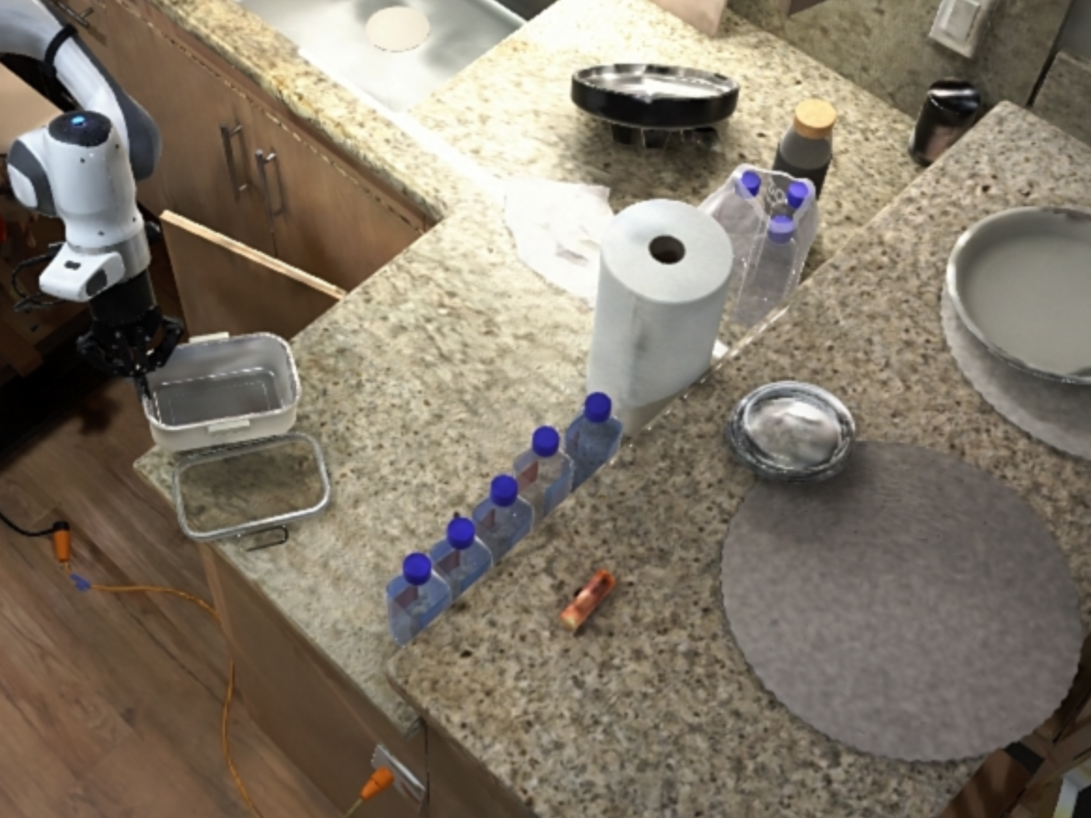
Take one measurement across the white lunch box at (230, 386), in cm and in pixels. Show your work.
Actual size ≈ 19.0 cm
Edges: (142, 400), (297, 376)
Size in the image = √((297 − 142)² + (400 − 376)²) = 157 px
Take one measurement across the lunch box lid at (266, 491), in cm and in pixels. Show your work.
Actual size ≈ 18.9 cm
Edges: (176, 508), (327, 480)
Size in the image = √((327 − 176)² + (508 − 480)²) = 154 px
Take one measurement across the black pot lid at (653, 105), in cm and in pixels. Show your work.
Actual size ≈ 22.4 cm
Edges: (570, 95), (730, 115)
Size in the image = √((730 − 570)² + (115 − 95)²) = 161 px
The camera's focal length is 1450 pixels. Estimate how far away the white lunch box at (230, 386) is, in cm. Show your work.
Distance from the camera = focal length × actual size / size in the image = 1450 × 19.0 / 157 = 175.5 cm
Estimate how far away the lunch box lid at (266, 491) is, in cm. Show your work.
Distance from the camera = focal length × actual size / size in the image = 1450 × 18.9 / 154 = 178.0 cm
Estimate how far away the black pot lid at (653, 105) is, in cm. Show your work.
Distance from the camera = focal length × actual size / size in the image = 1450 × 22.4 / 161 = 201.7 cm
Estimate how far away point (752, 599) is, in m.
1.573
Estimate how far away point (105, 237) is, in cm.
159.9
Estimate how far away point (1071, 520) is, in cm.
161.8
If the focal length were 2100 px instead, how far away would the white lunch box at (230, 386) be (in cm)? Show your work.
Distance from the camera = focal length × actual size / size in the image = 2100 × 19.0 / 157 = 254.1 cm
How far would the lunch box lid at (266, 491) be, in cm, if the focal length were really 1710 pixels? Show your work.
Distance from the camera = focal length × actual size / size in the image = 1710 × 18.9 / 154 = 209.9 cm
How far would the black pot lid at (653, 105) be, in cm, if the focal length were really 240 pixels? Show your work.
Distance from the camera = focal length × actual size / size in the image = 240 × 22.4 / 161 = 33.4 cm
